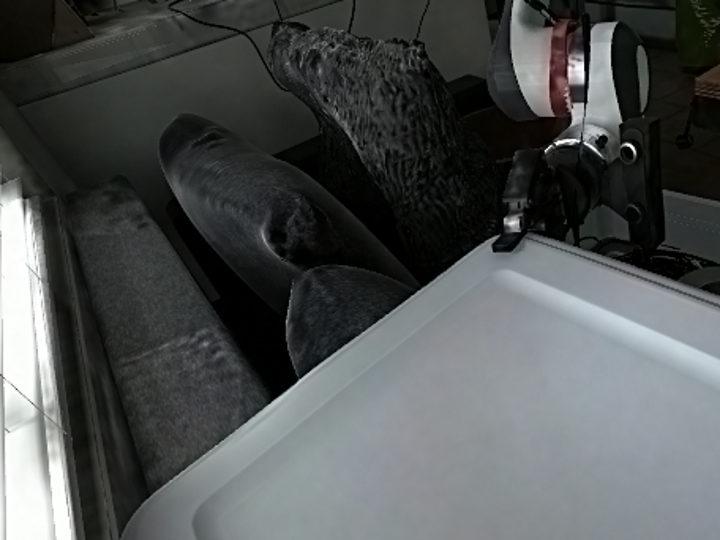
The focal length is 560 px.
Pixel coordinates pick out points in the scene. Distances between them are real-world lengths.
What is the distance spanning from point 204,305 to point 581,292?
1.510ft

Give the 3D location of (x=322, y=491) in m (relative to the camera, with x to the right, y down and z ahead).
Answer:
(-0.021, 0.152, 0.380)

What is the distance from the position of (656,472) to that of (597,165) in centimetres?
37.1

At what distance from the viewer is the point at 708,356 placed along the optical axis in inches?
11.77

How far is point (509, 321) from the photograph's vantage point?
0.422m

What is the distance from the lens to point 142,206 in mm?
1050

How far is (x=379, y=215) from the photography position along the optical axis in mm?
1282

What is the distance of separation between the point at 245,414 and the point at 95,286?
401 mm

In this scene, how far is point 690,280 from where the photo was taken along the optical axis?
2.648 ft

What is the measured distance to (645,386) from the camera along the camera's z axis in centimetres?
31.5

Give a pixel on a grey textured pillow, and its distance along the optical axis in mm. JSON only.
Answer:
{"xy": [393, 92], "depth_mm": 743}

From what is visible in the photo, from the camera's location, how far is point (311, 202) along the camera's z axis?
2.383 ft

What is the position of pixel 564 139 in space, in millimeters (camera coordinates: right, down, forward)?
(223, -137, 581)

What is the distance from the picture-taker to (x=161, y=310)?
725mm

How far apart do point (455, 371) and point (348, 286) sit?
0.228 meters
